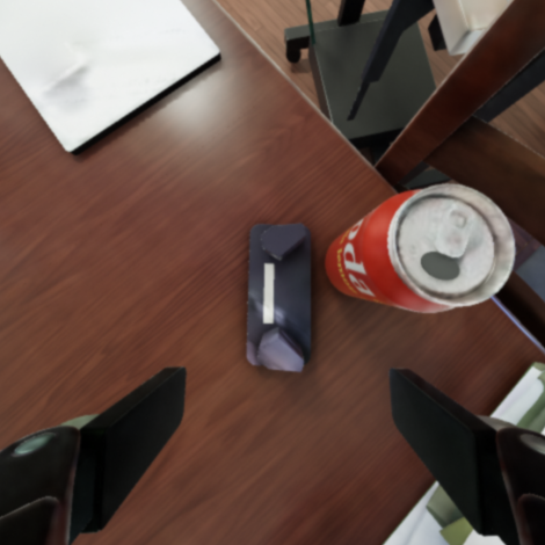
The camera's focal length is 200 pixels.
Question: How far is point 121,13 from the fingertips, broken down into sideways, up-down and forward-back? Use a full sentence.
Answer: For the tool tip to get to point 121,13, move it 18.8 cm to the left, 34.8 cm up and 9.9 cm forward.

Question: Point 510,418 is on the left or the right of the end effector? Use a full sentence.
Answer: Point 510,418 is positioned to the gripper's right.

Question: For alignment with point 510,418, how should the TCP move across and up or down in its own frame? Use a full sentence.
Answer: Aligning the claw with point 510,418 in the gripper's own frame takes 19.8 cm to the right and 7.6 cm down.

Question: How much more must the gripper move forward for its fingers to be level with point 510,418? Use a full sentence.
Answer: The forward offset of point 510,418 from the gripper's fingertips along the gripper's pointing direction is 8.8 cm.

